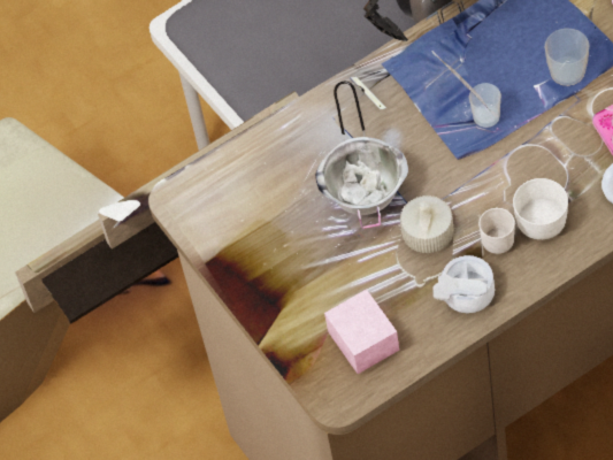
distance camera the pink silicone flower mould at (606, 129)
416 cm.
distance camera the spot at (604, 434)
471 cm.
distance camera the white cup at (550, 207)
411 cm.
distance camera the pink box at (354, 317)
398 cm.
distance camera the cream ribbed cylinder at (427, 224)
406 cm.
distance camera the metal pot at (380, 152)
415 cm.
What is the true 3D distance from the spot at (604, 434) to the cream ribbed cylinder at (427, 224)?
83 cm.
